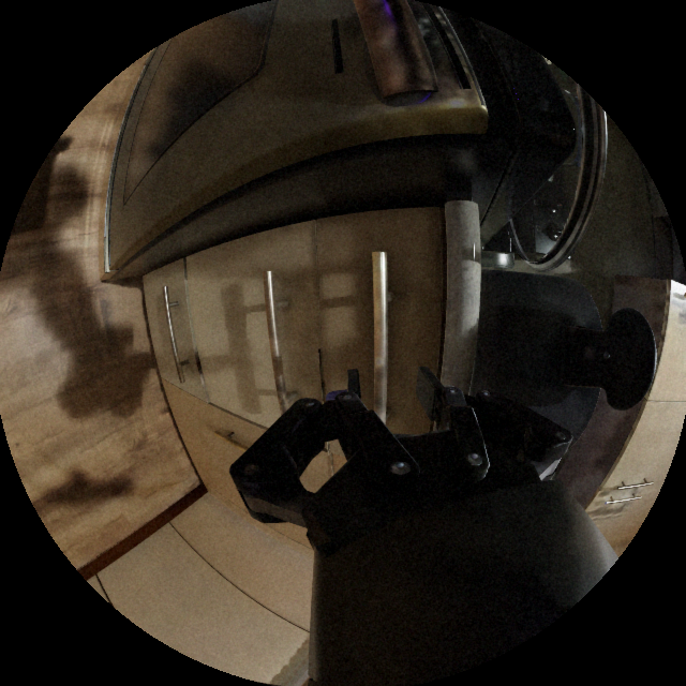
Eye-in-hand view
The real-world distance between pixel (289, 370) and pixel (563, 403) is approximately 12.1 in.
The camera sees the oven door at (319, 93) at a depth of 3.2 in.
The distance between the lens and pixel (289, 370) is 12.1 in.
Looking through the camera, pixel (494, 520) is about 1.0 in away.
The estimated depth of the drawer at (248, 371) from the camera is 13.7 in.
